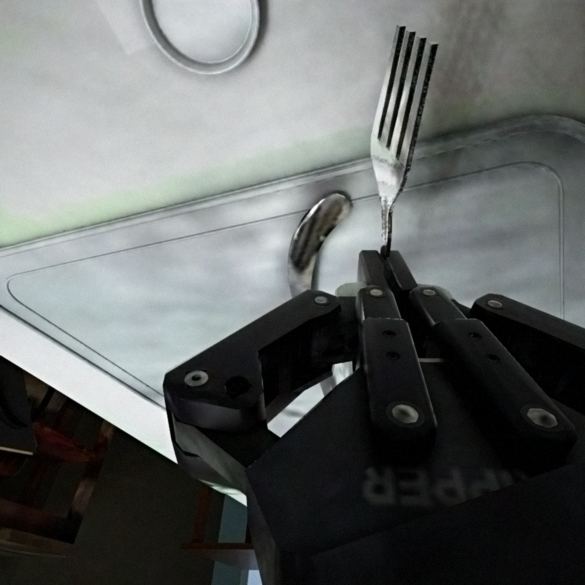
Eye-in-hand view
Query: How far is point (533,312) from me, looking through this camera? [mm] Digits only.
Result: 115
Query: Say the depth of the spoon at pixel (303,268). [mm] Digits only.
Result: 230
Query: How far away from the viewer does the fork at pixel (399,149) sit? [mm] Digits only.
Result: 119
Query: I'd like the distance from the camera to point (112,249). [mm] Digits only.
Result: 243
